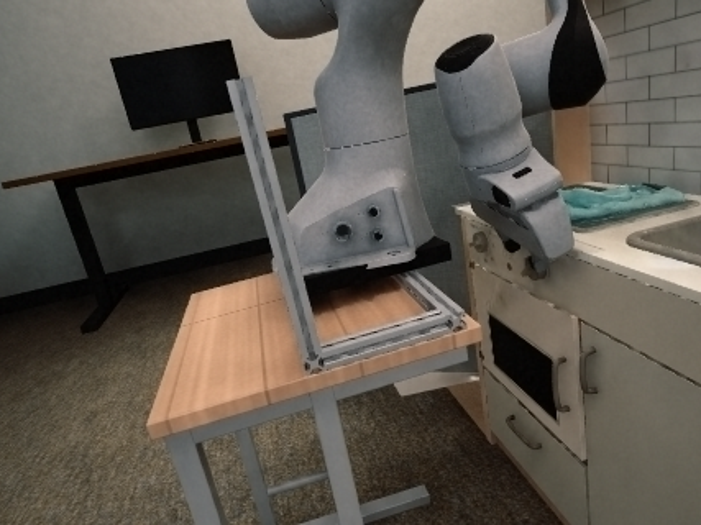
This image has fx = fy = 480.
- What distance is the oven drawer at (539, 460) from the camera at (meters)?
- Close to 0.83 metres.
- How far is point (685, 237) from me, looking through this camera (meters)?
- Around 0.59 metres.
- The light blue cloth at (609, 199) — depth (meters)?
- I'd say 0.73 metres.
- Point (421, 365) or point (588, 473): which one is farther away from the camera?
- It's point (588, 473).
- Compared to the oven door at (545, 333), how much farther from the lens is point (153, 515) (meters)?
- About 0.32 metres further away.
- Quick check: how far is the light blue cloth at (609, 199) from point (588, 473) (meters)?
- 0.40 metres or so.
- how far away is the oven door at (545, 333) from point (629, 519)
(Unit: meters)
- ~0.25 metres
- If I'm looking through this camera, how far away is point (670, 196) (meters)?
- About 0.69 metres from the camera.
